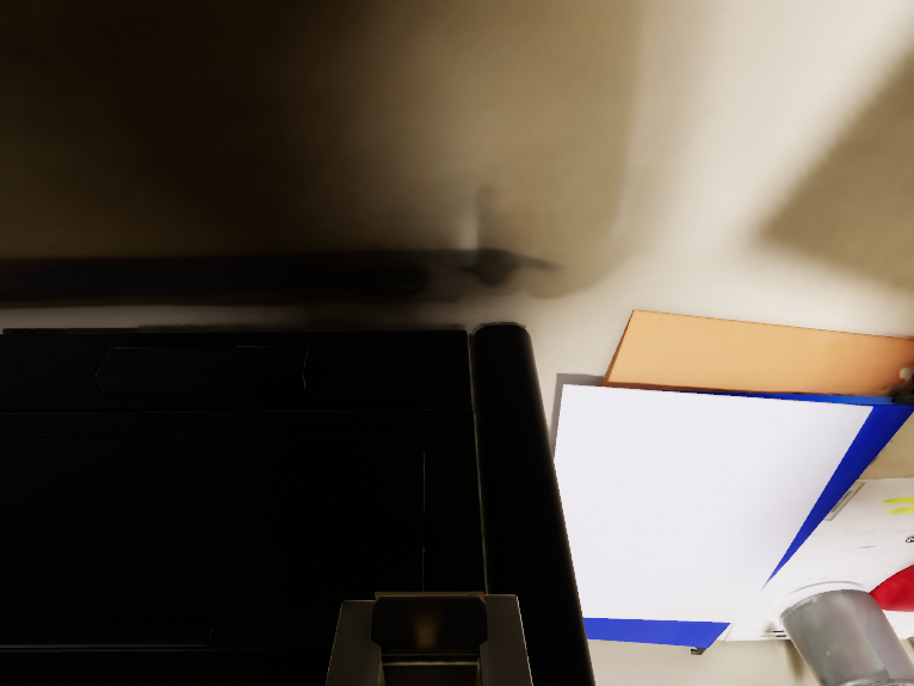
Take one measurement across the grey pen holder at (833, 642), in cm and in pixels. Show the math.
Real size ≈ 8.7 cm
Opposite edges: (815, 678), (894, 631)
Size in pixels = √((894 - 815)² + (678 - 631)²) = 92 px
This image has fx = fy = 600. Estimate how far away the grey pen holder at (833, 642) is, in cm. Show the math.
Distance = focal length × real size / size in pixels = 600 × 8.7 / 92 = 56.7 cm
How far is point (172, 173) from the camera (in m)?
0.306
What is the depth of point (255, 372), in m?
0.317
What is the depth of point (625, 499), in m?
0.459
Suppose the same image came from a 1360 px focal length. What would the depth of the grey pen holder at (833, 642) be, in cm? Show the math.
Distance = focal length × real size / size in pixels = 1360 × 8.7 / 92 = 128.6 cm
